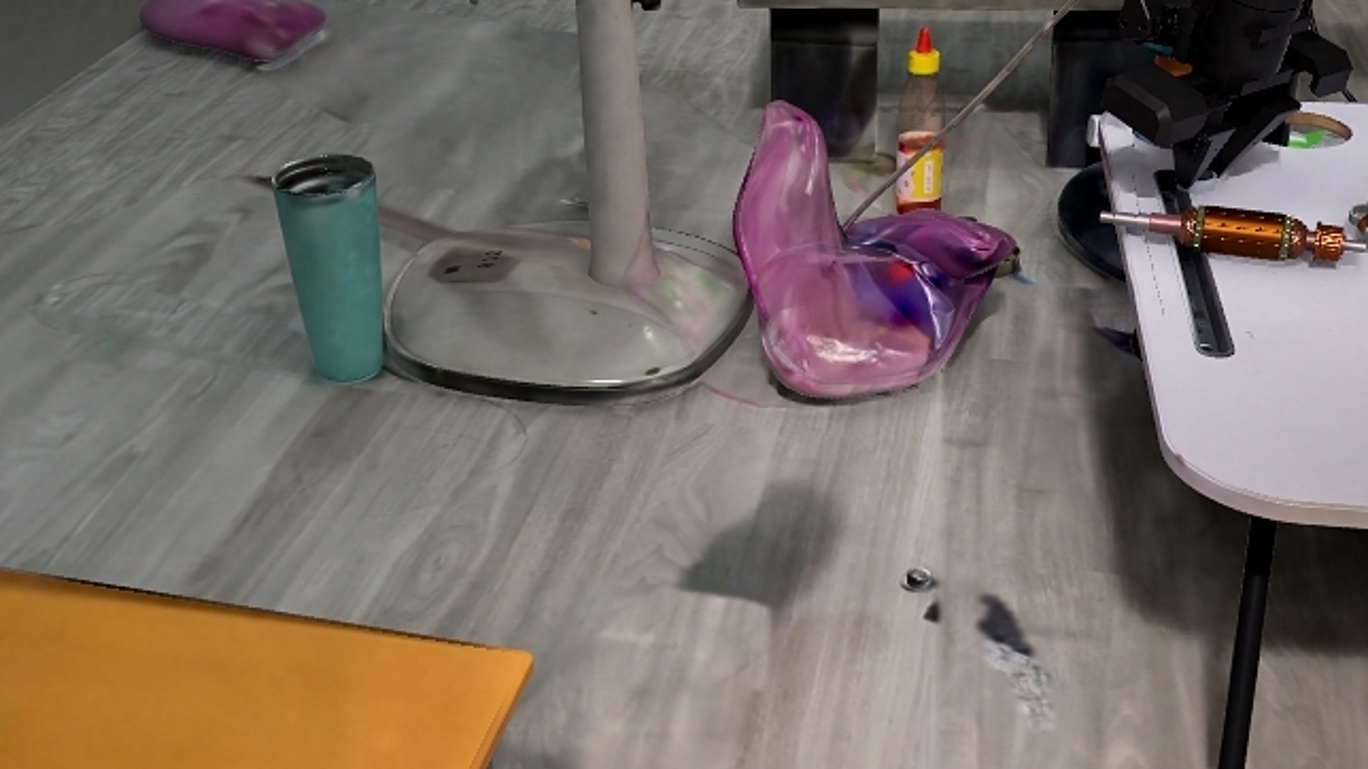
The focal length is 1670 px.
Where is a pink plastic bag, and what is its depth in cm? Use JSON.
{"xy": [835, 330], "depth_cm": 143.0}
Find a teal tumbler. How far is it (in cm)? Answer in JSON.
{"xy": [332, 226], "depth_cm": 146.0}
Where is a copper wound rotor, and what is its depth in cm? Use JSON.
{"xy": [1275, 245], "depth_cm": 109.9}
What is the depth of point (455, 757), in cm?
75.9
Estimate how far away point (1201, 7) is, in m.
1.148
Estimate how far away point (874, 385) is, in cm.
144.8
